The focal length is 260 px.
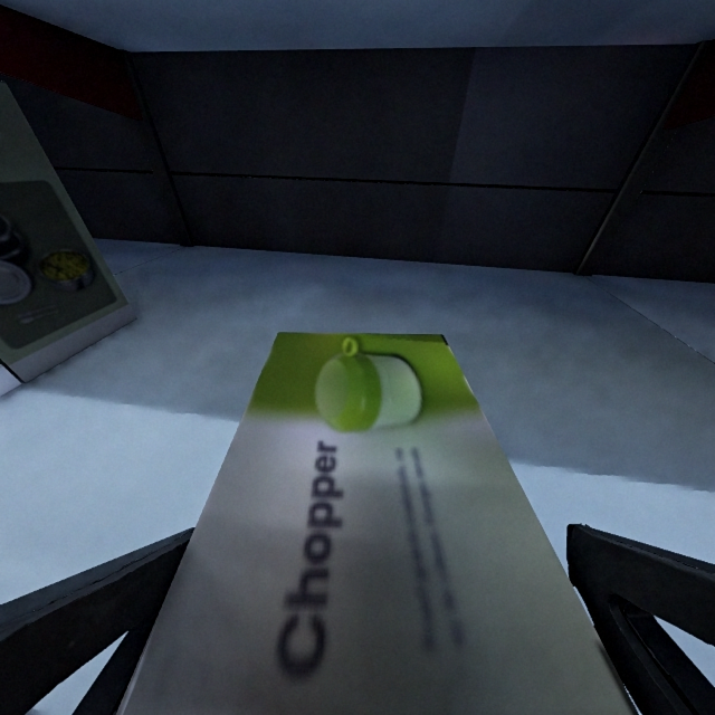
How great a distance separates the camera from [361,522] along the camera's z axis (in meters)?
0.062

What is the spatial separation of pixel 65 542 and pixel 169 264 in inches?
20.34

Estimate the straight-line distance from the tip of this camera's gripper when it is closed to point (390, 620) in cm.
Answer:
1.7

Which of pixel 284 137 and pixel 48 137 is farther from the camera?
pixel 48 137

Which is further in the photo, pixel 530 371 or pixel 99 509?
pixel 530 371

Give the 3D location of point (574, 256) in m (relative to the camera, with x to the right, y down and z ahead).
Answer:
(0.434, -0.202, 0.519)

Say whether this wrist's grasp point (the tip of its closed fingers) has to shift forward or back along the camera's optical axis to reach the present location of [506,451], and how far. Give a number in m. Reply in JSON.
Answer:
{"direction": "forward", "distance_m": 0.136}

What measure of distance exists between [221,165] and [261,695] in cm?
69.6

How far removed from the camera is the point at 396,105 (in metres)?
0.428

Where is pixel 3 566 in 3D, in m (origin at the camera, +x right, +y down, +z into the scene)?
(-0.189, 0.112, 0.139)

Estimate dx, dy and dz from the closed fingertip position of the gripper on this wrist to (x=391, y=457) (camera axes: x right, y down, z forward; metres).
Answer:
(0.003, -0.019, 0.011)

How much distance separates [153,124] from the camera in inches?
19.35

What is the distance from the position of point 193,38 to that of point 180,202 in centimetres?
27.4

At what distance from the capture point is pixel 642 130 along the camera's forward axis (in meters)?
0.402

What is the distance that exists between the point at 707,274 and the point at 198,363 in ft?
2.929

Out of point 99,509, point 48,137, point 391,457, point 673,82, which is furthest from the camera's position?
point 48,137

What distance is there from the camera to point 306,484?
0.069 metres

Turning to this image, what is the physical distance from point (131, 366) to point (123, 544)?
18.6cm

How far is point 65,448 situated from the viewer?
0.637 ft

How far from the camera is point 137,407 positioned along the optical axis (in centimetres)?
22.7

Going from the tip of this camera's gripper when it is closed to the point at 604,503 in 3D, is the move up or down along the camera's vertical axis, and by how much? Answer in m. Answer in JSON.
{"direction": "down", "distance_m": 0.049}

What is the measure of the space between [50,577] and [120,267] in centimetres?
54.7

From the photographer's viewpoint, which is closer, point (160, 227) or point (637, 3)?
point (637, 3)

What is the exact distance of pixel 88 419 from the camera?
8.49 inches

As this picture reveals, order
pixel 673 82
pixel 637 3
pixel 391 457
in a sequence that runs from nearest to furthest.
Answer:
pixel 391 457 → pixel 637 3 → pixel 673 82

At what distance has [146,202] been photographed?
58.5 centimetres

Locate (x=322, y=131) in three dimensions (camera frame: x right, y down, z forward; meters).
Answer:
(-0.063, -0.403, 0.463)
